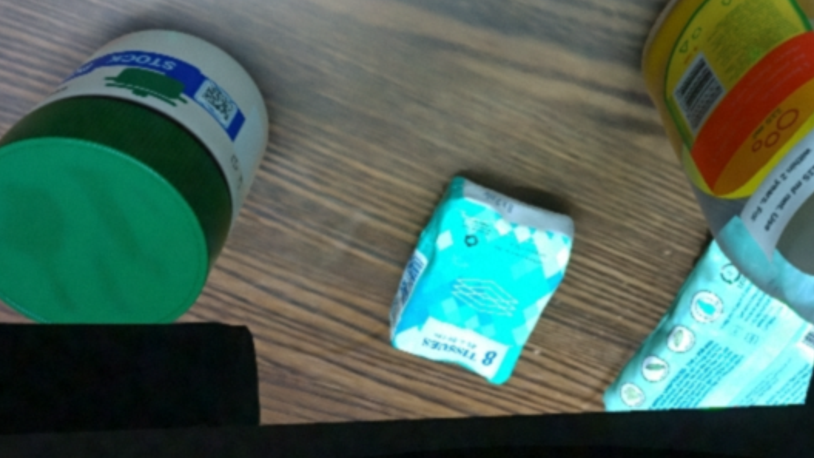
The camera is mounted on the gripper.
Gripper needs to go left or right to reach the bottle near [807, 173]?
right
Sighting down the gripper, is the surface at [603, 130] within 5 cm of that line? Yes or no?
yes
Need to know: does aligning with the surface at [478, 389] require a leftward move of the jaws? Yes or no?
yes
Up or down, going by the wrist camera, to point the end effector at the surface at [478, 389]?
down
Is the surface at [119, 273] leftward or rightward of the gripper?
left
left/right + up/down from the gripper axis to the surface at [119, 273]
11.0 cm left, 2.8 cm down
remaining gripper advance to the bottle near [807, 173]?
7.9 cm
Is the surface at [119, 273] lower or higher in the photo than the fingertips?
higher
